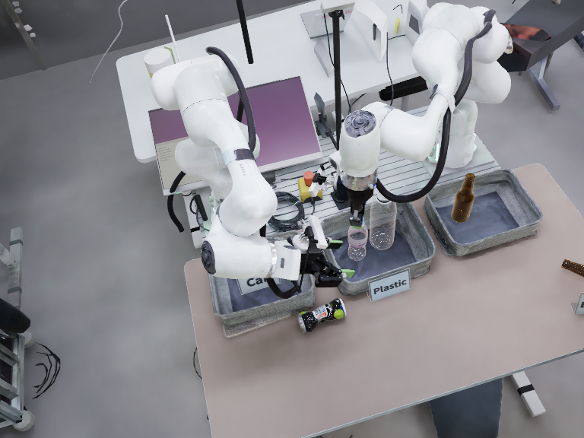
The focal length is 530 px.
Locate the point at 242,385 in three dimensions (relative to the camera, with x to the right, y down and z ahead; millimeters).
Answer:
(-131, 437, 1390)

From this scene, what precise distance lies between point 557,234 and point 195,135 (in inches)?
43.48

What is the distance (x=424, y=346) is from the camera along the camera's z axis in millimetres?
1403

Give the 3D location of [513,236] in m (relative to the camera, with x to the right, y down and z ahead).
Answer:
(0.642, 0.050, 1.529)

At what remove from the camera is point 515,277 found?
1496mm

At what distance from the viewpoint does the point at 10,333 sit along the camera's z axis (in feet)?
7.65

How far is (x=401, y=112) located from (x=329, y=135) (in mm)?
802

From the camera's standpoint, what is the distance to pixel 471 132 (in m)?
1.80

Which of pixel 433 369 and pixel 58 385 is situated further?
pixel 58 385

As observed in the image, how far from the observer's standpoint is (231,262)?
3.468ft

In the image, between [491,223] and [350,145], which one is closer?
[350,145]

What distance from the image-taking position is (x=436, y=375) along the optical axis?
1.35 meters

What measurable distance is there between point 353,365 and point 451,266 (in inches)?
16.39

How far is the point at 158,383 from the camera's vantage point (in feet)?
7.58

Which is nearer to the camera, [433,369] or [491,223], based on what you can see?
[433,369]

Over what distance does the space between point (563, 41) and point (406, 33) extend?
893mm

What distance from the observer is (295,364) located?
55.45 inches
